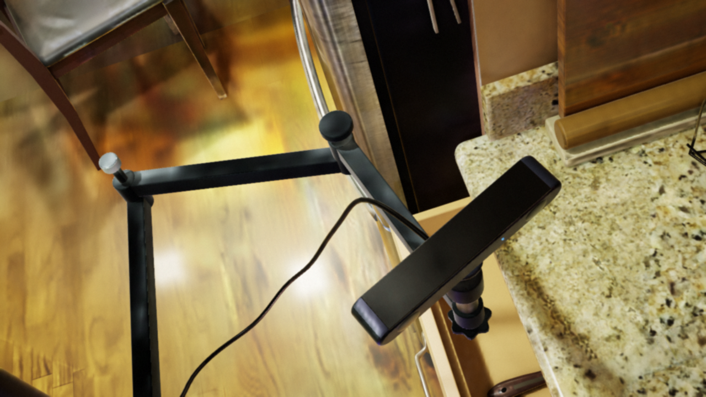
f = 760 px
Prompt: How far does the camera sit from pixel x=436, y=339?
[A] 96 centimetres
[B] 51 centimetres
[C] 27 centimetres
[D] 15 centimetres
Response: [A] 96 centimetres

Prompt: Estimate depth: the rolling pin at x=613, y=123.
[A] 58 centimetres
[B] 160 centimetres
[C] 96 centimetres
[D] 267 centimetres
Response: [C] 96 centimetres

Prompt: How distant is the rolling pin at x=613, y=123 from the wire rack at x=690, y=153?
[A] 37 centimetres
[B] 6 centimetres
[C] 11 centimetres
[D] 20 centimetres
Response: [C] 11 centimetres

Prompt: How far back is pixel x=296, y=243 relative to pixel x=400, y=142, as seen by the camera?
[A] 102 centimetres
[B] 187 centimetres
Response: [A] 102 centimetres

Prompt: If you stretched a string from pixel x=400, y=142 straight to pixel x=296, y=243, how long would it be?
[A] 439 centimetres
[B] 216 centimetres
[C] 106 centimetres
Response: [C] 106 centimetres

